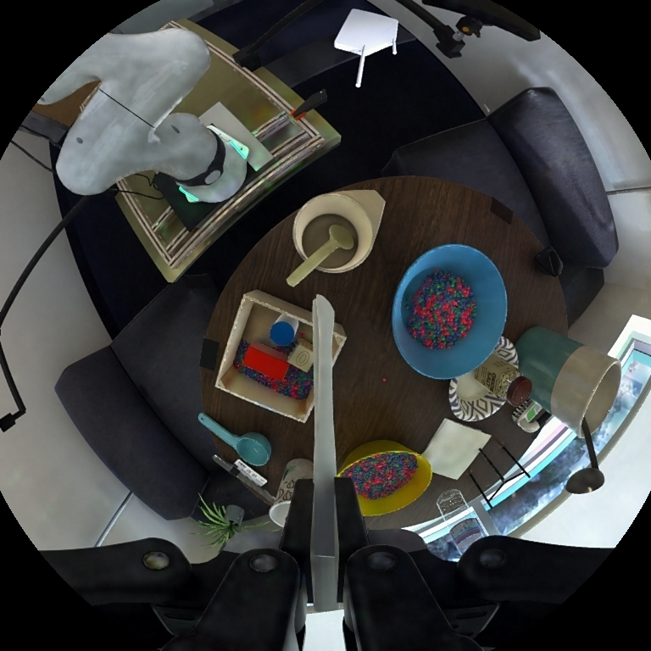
What distance is the blue bowl at (464, 354) from the camera at? Roughly is fine. About 32cm.
Estimate the true distance between the blue bowl at (464, 354) and the folded paper napkin at (449, 444). Roughly is fine. About 21cm.
In this picture, how far from the camera is the folded paper napkin at (449, 444)? Roughly is fine. About 41cm.
Let me know the depth of the thin whitish utensil at (325, 546). Roughly is fine. About 5cm.
The ladle at (587, 431) — depth? Roughly is fine. About 20cm.
